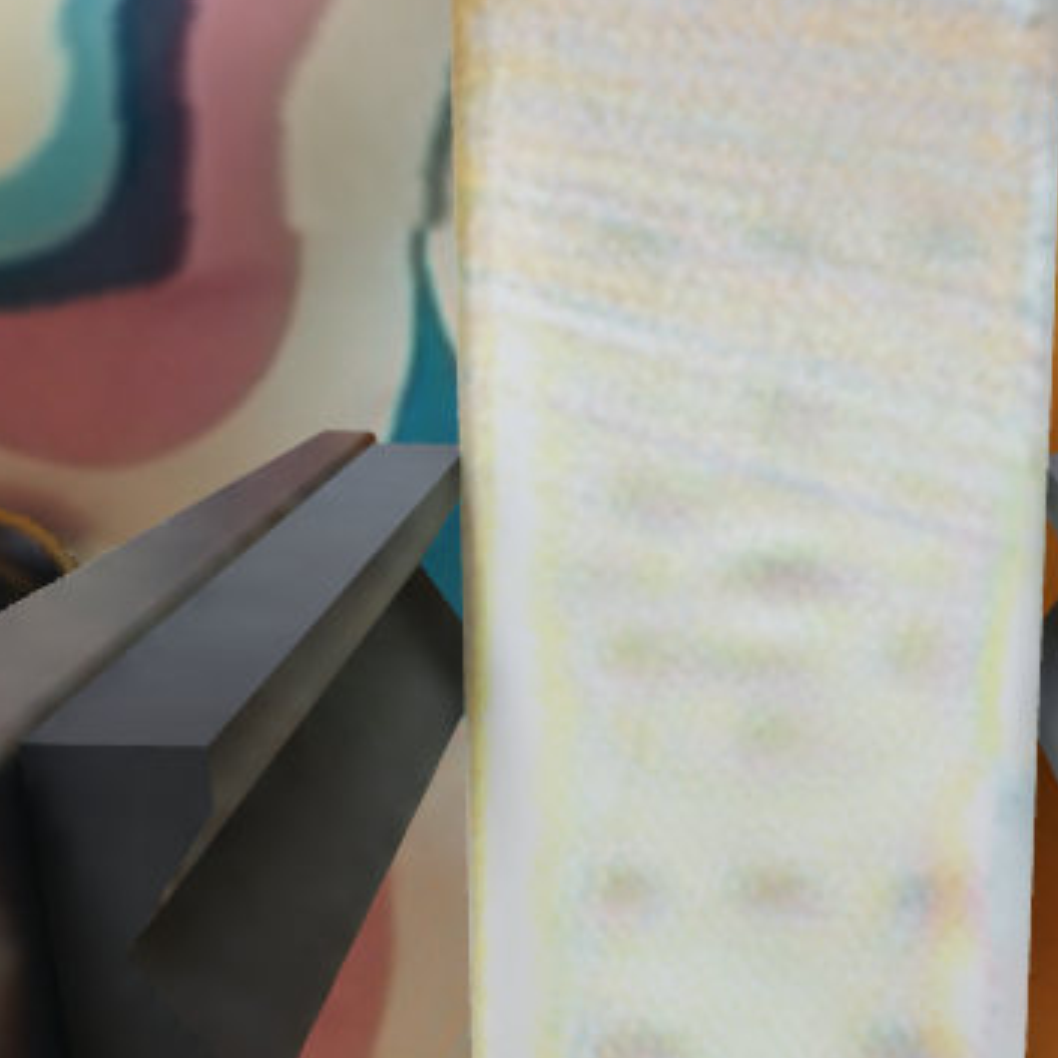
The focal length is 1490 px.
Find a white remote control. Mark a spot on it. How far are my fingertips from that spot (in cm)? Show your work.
Where the fingertips would meet: pixel (748, 559), depth: about 12.1 cm
White remote control: pixel (704, 512), depth: about 11.0 cm
Ahead = object depth - fingertip depth = 11.0 - 12.1 = -1.1 cm
Right of the fingertips: about -0.4 cm
Down from the fingertips: about -0.2 cm
Distance = sqrt(ahead^2 + right^2 + down^2) = sqrt((-1.1)^2 + (-0.4)^2 + (-0.2)^2) = 1.2 cm
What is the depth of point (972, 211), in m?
0.107
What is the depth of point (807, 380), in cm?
10.8
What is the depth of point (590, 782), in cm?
11.2
